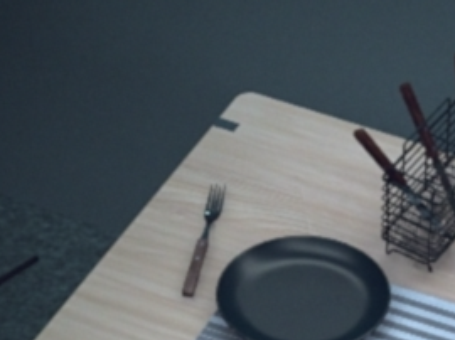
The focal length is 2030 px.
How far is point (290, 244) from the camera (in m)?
2.54
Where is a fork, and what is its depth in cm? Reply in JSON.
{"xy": [196, 270], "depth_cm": 250.7}
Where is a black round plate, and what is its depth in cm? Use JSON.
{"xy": [292, 285], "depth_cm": 249.9}
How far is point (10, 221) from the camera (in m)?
3.56
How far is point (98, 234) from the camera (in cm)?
354.4
